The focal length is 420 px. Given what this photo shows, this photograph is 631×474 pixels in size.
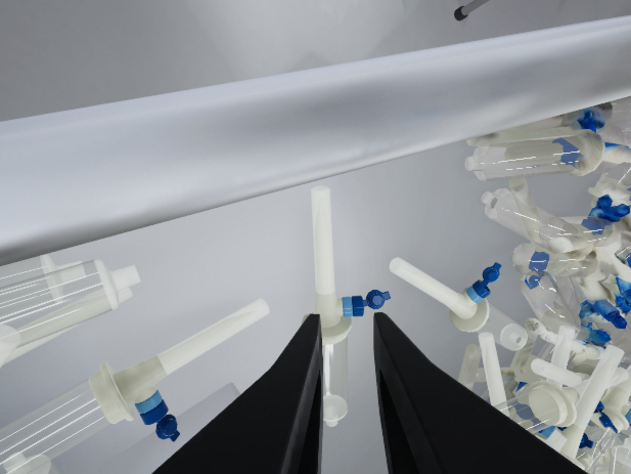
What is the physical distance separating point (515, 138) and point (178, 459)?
0.492 feet

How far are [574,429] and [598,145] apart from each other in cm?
11.4

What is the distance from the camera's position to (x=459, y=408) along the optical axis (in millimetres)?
63

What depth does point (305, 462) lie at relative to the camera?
9.3cm

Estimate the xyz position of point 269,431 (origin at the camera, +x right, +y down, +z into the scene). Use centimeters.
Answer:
(-0.6, 2.7, 6.0)

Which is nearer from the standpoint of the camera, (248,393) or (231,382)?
(248,393)

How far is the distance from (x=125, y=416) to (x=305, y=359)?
0.205 ft

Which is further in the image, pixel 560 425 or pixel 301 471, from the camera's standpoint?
pixel 560 425

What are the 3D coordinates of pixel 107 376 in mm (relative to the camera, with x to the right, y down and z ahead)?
(-56, 37, 114)

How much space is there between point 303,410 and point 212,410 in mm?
83

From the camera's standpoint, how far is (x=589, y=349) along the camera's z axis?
0.21 m

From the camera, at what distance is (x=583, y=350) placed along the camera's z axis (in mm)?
221

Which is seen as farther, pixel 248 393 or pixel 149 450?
pixel 149 450

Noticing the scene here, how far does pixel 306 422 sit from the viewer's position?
0.246ft

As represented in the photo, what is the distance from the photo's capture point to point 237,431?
60 mm

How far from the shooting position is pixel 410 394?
2.67 inches

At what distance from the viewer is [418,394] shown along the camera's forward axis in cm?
6.8
